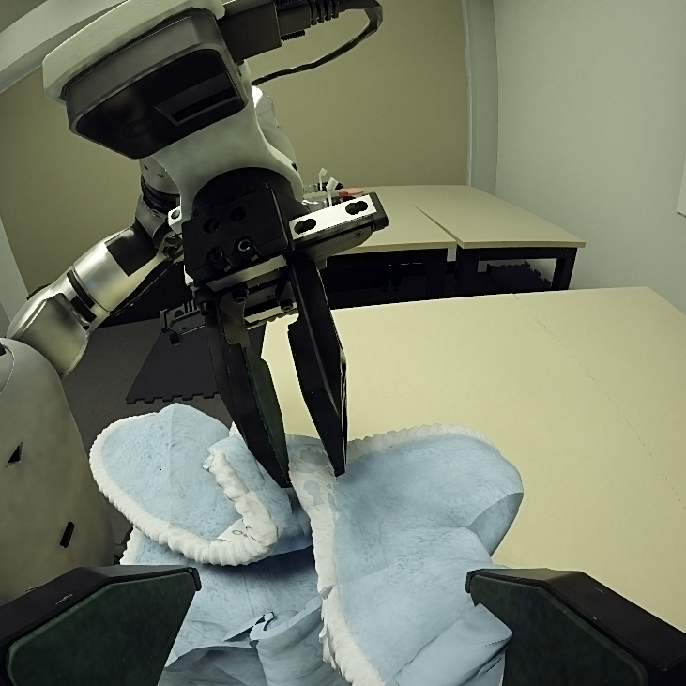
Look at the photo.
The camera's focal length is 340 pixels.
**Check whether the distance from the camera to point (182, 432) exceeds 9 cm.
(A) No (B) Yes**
(B)

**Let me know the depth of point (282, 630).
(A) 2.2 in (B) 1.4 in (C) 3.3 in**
(C)

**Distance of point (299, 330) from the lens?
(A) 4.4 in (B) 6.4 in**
(A)

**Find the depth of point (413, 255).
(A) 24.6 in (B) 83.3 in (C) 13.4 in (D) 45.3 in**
(D)

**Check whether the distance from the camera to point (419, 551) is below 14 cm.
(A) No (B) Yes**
(B)

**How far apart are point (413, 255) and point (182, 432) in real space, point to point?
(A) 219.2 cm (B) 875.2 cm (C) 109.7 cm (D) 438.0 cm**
(C)

